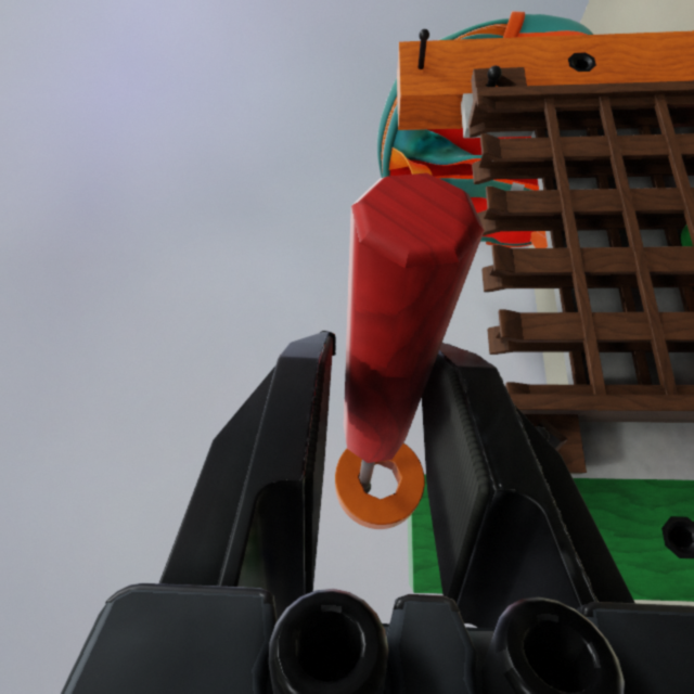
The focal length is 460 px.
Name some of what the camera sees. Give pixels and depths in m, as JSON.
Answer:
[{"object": "orange ring", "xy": [403, 497], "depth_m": 0.151}, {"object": "brown lattice panel", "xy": [586, 271], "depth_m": 0.223}]

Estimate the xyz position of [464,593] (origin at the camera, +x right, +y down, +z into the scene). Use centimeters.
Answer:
(1.6, 3.4, 6.3)

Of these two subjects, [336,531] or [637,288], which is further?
[336,531]

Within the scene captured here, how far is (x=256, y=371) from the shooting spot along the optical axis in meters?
0.74

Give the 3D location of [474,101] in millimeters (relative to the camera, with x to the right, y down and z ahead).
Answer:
(74, -142, 267)

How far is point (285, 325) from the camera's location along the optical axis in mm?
768

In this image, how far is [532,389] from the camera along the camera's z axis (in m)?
0.20

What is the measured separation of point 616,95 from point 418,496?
252 millimetres

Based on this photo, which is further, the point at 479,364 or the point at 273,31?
the point at 273,31

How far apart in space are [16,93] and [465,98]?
1111mm

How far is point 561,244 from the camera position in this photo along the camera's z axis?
24.6cm

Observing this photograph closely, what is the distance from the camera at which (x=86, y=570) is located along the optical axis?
65.5 cm

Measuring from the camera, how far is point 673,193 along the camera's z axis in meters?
0.24

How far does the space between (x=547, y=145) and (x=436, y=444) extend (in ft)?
0.76

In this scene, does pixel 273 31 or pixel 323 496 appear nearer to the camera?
pixel 323 496

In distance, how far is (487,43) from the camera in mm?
310

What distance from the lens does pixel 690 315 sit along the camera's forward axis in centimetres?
21.3

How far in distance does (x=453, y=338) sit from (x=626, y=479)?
1.773 feet
